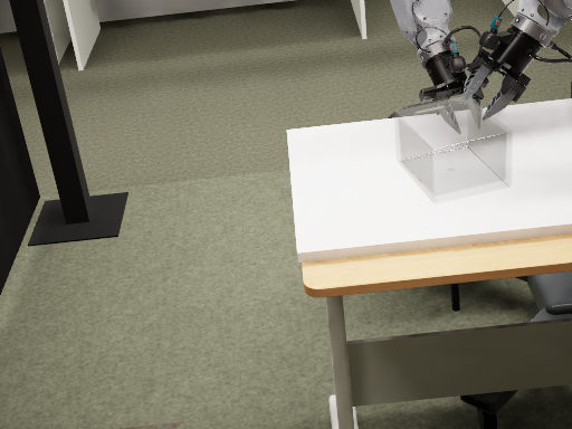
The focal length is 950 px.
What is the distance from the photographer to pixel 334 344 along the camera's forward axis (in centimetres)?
181.4

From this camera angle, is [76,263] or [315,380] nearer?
[315,380]

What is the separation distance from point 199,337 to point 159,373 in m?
0.169

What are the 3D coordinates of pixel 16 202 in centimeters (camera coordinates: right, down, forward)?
(-86.0, -3.7, 301.8)

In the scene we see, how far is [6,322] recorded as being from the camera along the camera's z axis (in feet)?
9.006

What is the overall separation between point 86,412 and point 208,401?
1.005 ft

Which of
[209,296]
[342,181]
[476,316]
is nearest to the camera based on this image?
[342,181]

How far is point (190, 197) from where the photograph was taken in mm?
3294

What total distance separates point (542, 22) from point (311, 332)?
1.171 m

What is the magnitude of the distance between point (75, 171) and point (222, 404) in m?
1.121

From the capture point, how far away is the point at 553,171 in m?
1.761

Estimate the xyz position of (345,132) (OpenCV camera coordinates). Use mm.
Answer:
(126, -174, 2001)

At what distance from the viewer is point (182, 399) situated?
2368mm

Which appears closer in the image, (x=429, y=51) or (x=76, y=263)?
(x=429, y=51)

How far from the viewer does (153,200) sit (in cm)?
330.1

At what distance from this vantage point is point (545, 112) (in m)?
1.985

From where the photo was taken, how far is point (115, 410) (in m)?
2.358
